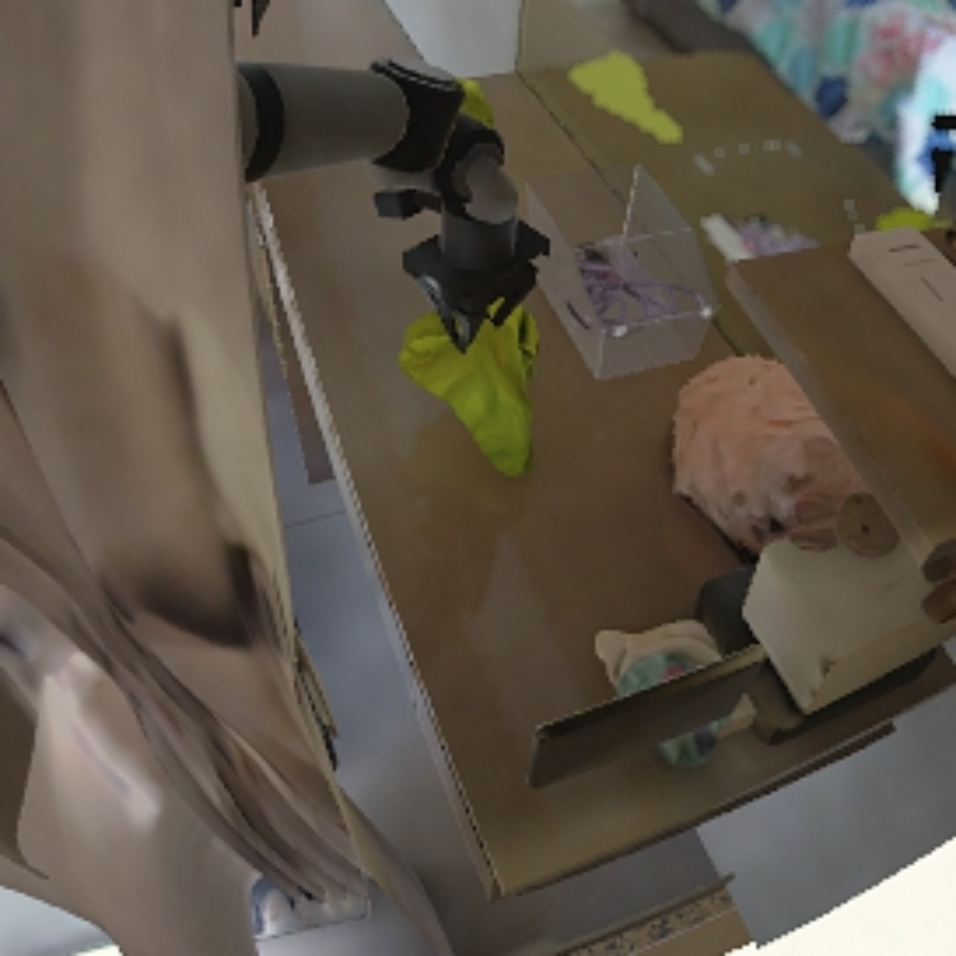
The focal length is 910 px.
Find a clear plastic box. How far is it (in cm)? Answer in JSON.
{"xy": [667, 274], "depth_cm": 83.1}
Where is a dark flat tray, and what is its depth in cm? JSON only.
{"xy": [768, 705], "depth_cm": 62.2}
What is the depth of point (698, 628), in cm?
68.0
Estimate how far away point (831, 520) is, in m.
0.64
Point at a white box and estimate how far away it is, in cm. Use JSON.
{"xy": [849, 621], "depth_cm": 58.0}
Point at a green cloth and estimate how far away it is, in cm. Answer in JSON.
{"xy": [474, 386], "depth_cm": 75.0}
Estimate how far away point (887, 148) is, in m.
0.62
